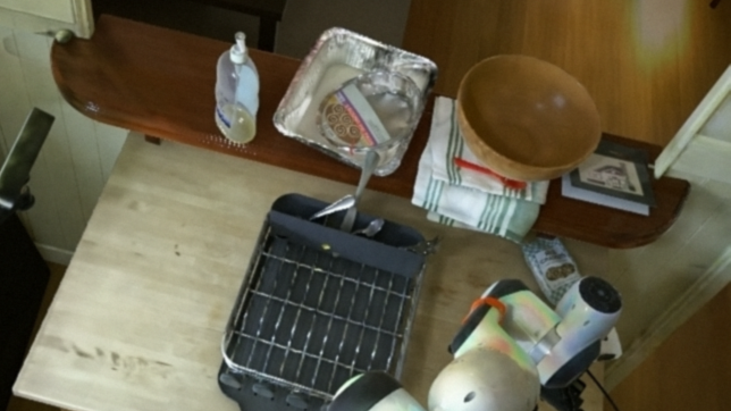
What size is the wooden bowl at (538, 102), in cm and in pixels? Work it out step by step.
Actual span ≈ 28.9 cm
Opposite edges: (457, 118), (601, 118)
Span in the image = 601 − 457 = 144 px
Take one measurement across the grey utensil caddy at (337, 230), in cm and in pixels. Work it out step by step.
Actual span ≈ 30.2 cm
Opposite edges: (270, 210), (425, 256)
Span in the image = √((425 − 270)² + (256 − 210)²) = 162 px
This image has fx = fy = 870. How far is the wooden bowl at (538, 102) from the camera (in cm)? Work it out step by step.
Distance = focal length × actual span / span in the image = 870 × 28.9 / 144 = 174.6 cm
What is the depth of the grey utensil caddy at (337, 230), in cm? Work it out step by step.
Distance = focal length × actual span / span in the image = 870 × 30.2 / 162 = 162.2 cm
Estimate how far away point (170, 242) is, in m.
1.757
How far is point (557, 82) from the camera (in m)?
1.750
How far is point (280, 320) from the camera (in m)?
1.646
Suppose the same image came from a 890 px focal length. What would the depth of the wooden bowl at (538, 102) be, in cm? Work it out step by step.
Distance = focal length × actual span / span in the image = 890 × 28.9 / 144 = 178.6 cm
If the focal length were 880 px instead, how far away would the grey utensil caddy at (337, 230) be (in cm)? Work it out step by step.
Distance = focal length × actual span / span in the image = 880 × 30.2 / 162 = 164.0 cm
